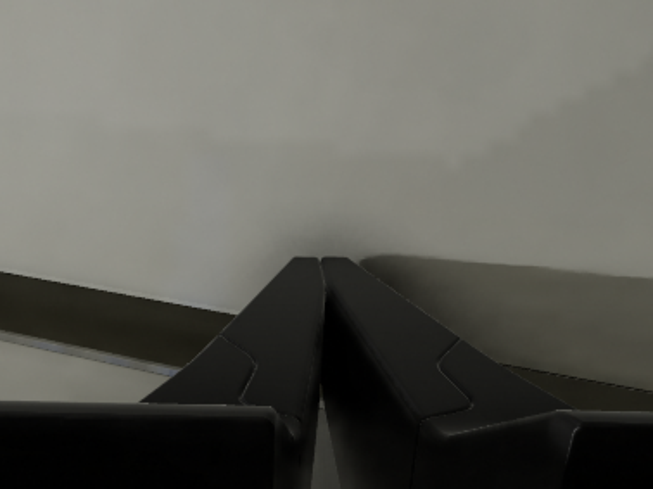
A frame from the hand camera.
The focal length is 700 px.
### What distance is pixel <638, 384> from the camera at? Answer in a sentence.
It's about 11.1 cm away.

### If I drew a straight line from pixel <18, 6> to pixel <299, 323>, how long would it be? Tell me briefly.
Roughly 7.4 cm in a straight line.

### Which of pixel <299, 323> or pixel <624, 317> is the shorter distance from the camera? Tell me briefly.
Looks like pixel <299, 323>.

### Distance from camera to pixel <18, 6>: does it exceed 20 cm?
no

